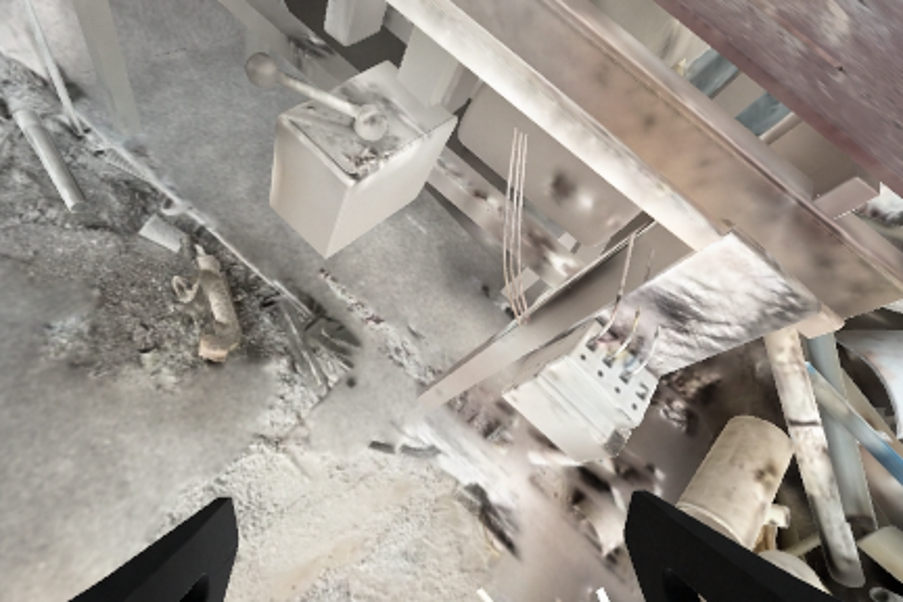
[request] Looking down from my wrist, is the spot at pixel (824, 113) off to my left?
[reply] no
[request] Can you tell which is nearer the fingertips, the spot at pixel (832, 78) or the spot at pixel (809, 21)? Tell me briefly.
[reply] The spot at pixel (832, 78) is nearer.
[request] For this image, determine the depth of the spot at pixel (824, 113). (in centimeters) Tell me briefly.
[reply] The camera is 22.4 cm from the spot at pixel (824, 113).
